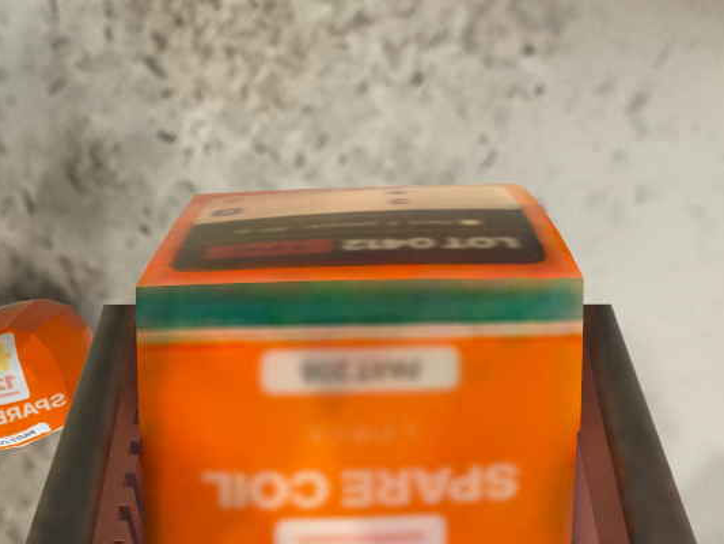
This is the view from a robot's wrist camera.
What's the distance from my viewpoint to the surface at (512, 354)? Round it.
about 11 cm
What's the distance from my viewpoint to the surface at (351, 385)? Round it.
about 11 cm
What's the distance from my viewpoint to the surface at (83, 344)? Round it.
about 24 cm
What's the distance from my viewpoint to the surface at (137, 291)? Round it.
about 11 cm
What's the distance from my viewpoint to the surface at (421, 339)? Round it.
about 11 cm
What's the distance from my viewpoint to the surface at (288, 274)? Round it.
about 11 cm
